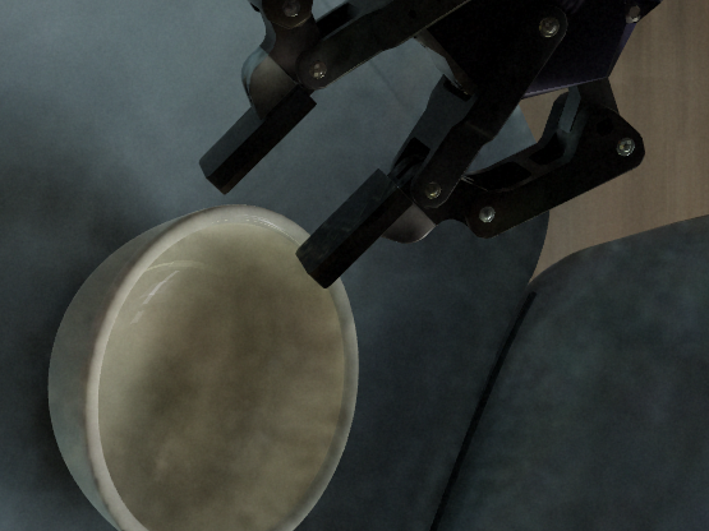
**Question:** distance camera the white bowl @ [196, 335]
(in centimetres) A rough figure will do.
**Answer:** 49cm

**Question:** What's the distance to the point at [514, 418] from the camera position, in centimetres? A rough figure will do.
**Answer:** 65cm

**Question:** Next, the distance between the point at [120, 147] and the white bowl @ [196, 335]. (in centimetres) A rough figure will do.
**Answer:** 8cm

